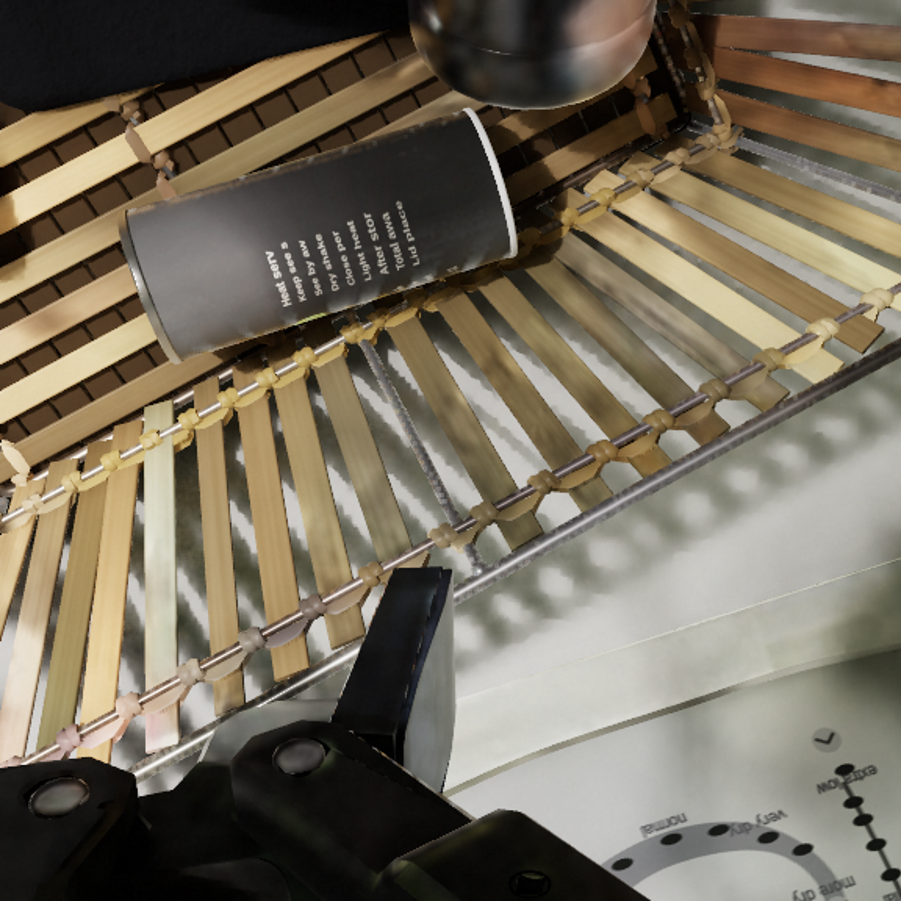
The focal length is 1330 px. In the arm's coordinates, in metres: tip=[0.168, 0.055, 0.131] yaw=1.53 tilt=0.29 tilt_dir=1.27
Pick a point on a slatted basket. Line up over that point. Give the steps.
Slatted basket: at (154, 130)
Going straight down, the gripper lands at: (491, 223)
Gap right in the image ≈ -0.080 m
Gap up in the image ≈ 0.019 m
Image right, in the arm's axes = (cos(yaw), sin(yaw)) = (cos(1.53), sin(1.53)) = (0.041, 0.999)
Image up, in the arm's axes = (-sin(yaw), cos(yaw)) = (-0.999, 0.041)
Move = gap right × image right + gap up × image up = -0.080 × (0.041, 0.999) + 0.019 × (-0.999, 0.041) = (-0.022, -0.079) m
Target = tip + move = (0.168, 0.055) + (-0.022, -0.079) = (0.146, -0.024) m
Distance to move = √((-0.022)² + (-0.079)²) = 0.082 m
Lined up to begin with (within 0.02 m)? 0.082 ≥ 0.02, so no
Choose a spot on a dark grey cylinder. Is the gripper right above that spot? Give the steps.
Dark grey cylinder: at (233, 257)
Going straight down, the gripper lands at: (491, 223)
Gap right in the image ≈ -0.064 m
Gap up in the image ≈ -0.005 m
Image right, in the arm's axes = (cos(yaw), sin(yaw)) = (cos(1.53), sin(1.53)) = (0.041, 0.999)
Image up, in the arm's axes = (-sin(yaw), cos(yaw)) = (-0.999, 0.041)
Move = gap right × image right + gap up × image up = -0.064 × (0.041, 0.999) + (-0.005) × (-0.999, 0.041) = (0.002, -0.064) m
Target = tip + move = (0.168, 0.055) + (0.002, -0.064) = (0.170, -0.009) m
Distance to move = √(0.002² + (-0.064)²) = 0.064 m
Lined up (within 0.02 m)? 0.064 ≥ 0.02, so no
